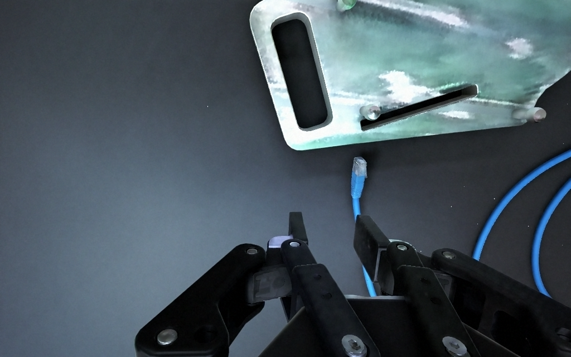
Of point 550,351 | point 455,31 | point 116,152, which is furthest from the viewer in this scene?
point 116,152

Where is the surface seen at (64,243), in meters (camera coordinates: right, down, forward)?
(-0.214, 0.063, 0.279)

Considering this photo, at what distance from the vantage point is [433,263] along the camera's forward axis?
0.398ft

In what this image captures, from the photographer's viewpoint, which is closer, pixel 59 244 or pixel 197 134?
pixel 197 134

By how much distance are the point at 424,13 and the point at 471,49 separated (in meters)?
0.049

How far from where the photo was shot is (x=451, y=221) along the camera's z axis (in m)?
0.301

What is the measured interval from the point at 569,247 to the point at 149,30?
47.8 centimetres

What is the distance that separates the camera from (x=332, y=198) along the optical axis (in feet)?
0.932

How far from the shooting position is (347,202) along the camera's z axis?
28.7 cm

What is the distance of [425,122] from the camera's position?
0.800 ft

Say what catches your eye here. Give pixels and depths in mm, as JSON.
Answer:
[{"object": "blue cable", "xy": [478, 246], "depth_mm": 303}]

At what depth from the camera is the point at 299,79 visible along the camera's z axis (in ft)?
0.818

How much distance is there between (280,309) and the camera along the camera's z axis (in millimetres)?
319

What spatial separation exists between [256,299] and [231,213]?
0.170m

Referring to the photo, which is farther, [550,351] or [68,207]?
[68,207]

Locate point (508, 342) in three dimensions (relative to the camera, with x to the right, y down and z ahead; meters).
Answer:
(0.080, 0.058, 0.103)

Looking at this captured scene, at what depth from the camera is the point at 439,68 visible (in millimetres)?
232

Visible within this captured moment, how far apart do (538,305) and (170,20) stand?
0.907 ft
